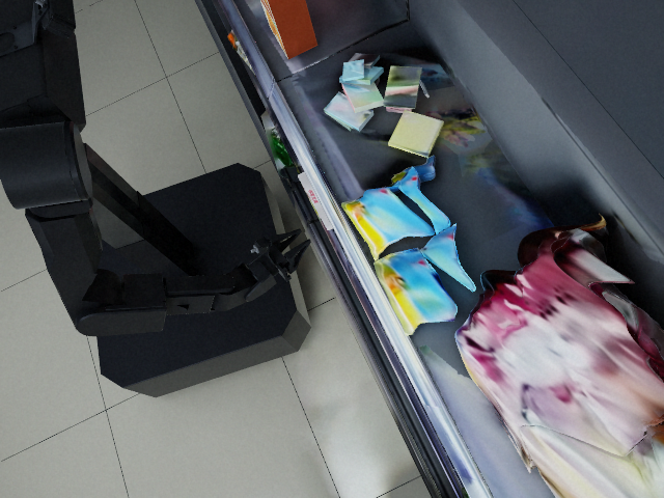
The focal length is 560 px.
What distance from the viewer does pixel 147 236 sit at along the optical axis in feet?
4.603

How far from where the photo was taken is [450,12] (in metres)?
0.970

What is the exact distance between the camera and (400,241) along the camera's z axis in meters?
1.008

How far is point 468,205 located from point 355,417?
92.9 cm

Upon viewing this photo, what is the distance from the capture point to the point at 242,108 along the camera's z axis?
7.300 feet

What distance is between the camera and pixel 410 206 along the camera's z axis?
1.030 metres

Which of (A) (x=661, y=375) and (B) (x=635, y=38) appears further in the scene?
(A) (x=661, y=375)

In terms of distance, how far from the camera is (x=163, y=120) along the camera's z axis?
7.446 feet

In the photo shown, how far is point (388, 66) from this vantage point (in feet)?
3.794

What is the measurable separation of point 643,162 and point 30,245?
6.987 feet

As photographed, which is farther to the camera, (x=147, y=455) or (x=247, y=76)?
(x=247, y=76)

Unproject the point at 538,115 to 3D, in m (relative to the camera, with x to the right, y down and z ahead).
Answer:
(0.307, -0.198, 0.839)

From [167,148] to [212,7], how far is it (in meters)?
0.578

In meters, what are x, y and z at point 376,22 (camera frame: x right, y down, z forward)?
(0.094, -0.484, 1.206)

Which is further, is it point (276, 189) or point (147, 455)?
point (276, 189)

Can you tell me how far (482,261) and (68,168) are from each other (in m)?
0.671

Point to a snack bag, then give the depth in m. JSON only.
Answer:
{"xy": [576, 342], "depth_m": 0.766}

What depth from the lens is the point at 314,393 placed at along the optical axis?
1.758m
